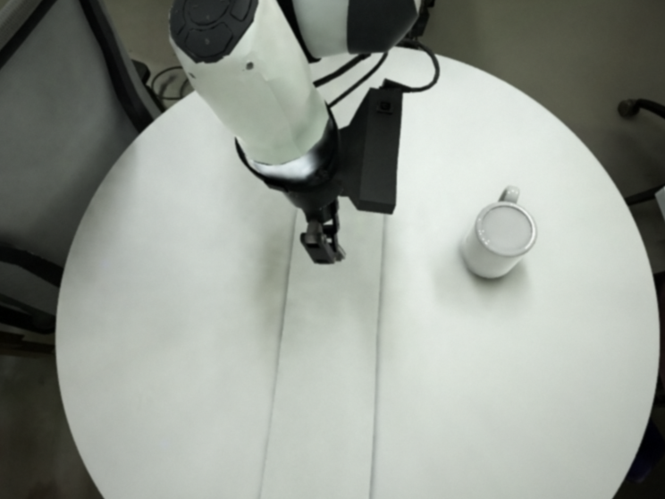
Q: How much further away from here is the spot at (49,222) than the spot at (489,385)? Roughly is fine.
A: 6 inches
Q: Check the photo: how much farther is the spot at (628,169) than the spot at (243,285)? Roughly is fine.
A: 34 inches
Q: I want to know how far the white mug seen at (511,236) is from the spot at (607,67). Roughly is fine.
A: 60 inches
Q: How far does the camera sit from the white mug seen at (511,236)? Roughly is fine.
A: 24 inches
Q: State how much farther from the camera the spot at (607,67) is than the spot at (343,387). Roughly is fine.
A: 42 inches
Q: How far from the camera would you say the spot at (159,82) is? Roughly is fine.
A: 71 inches
